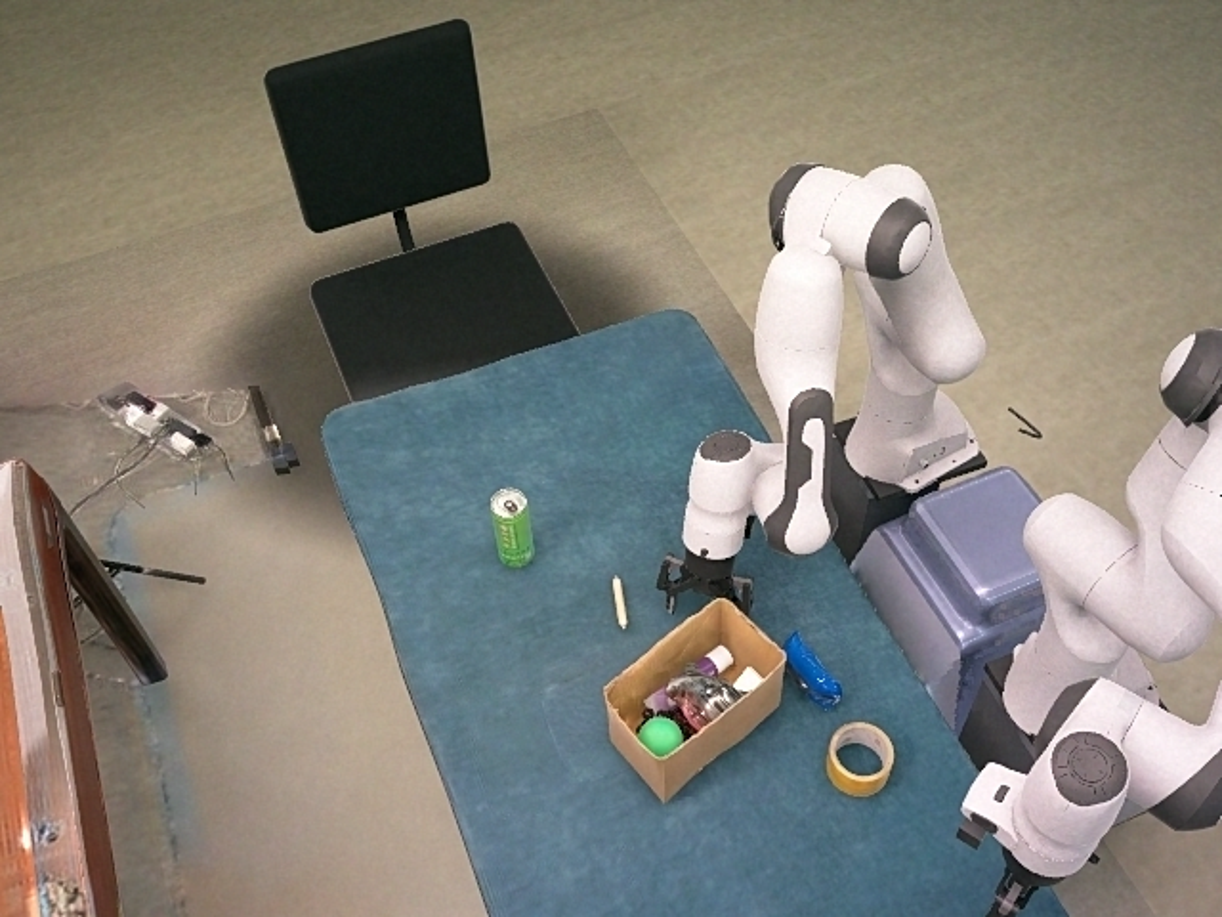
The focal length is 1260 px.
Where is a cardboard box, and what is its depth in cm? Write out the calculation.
Pixel: (732, 629)
Edge pixels: (622, 755), (765, 636)
Apparent span = √((765 − 622)² + (755 − 636)²) = 186 px
Actual span ≈ 26.6 cm
Depth = focal length × actual span / apparent span = 1260 × 26.6 / 186 = 180.2 cm
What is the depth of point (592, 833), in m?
1.766
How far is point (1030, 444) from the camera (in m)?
3.109
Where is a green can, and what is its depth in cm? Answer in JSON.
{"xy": [510, 545], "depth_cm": 198.5}
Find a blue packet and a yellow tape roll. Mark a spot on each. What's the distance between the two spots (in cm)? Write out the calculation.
Blue packet: pixel (799, 654), depth ≈ 187.6 cm
Yellow tape roll: pixel (856, 730), depth ≈ 180.3 cm
Difference in the image plane ≈ 12.0 cm
Depth difference = 187.6 − 180.3 = 7.3 cm
Distance = √(difference in the image plane² + depth difference²) = √(12.0² + 7.3²) = 14.0 cm
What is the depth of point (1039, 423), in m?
3.149
